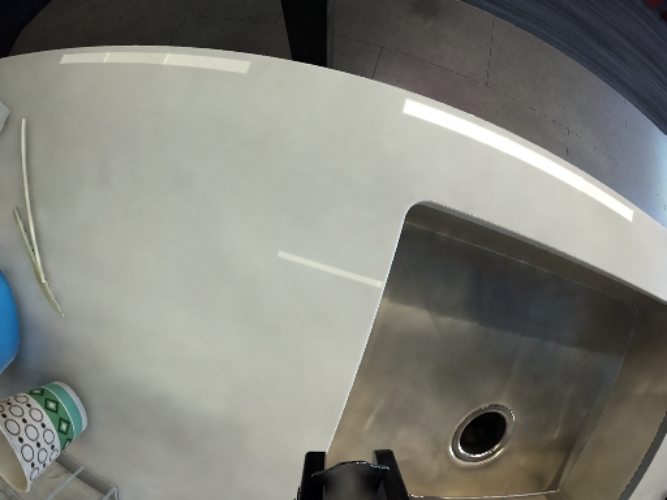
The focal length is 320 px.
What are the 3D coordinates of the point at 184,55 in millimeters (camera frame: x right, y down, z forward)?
(-135, -176, 226)

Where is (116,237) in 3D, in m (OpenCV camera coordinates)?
(-0.186, -0.011, 0.227)

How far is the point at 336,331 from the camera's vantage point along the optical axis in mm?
229

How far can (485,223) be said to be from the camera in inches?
9.26

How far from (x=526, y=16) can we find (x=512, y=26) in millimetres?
172

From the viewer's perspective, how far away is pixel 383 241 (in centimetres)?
22.9

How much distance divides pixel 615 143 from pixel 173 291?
74.90 inches

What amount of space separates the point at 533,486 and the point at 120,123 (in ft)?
2.776

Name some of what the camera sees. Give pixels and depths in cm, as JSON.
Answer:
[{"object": "paper coffee cup", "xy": [24, 414], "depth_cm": 14.9}, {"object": "pale utensil", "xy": [46, 292], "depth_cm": 22.4}]

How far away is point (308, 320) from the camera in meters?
0.229

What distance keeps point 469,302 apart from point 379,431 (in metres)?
0.226

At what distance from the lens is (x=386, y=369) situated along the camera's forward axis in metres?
0.402

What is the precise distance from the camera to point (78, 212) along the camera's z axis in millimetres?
226

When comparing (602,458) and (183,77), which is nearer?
(183,77)

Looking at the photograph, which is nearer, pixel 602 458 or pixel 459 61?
pixel 602 458

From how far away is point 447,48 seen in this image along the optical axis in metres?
1.090

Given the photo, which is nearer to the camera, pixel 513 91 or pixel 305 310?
pixel 305 310

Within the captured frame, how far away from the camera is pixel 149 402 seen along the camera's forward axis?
0.748 feet
